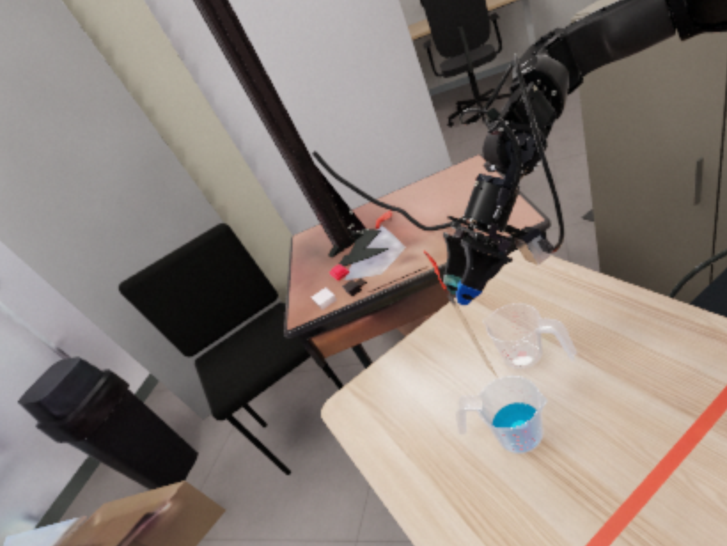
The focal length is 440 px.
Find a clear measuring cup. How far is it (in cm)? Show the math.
Position in the image: (523, 399)
Endpoints: (464, 395), (542, 424)
Size in the image = sqrt((542 - 464)**2 + (424 - 395)**2) = 83 px
True size ~ 12.1 cm
Distance = focal length * true size / size in the image = 440 * 12.1 / 83 = 64.1 cm
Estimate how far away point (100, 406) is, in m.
1.62
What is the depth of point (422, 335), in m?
0.94
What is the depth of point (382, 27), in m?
2.04
